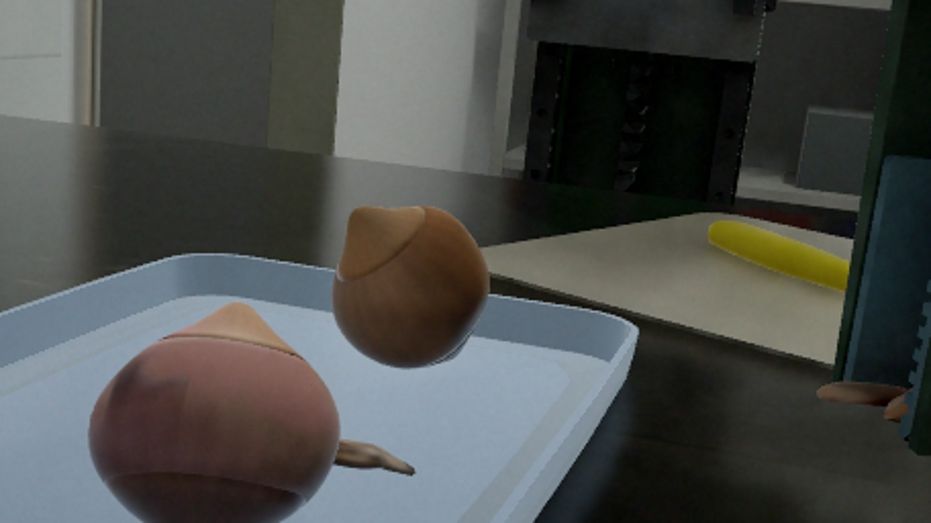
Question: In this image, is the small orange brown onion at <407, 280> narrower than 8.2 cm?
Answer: yes

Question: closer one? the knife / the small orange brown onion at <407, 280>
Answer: the small orange brown onion

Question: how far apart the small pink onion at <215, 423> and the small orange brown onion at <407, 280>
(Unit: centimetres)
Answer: about 10.6 cm

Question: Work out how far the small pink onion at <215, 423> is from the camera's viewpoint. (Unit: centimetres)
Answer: about 18.0 cm

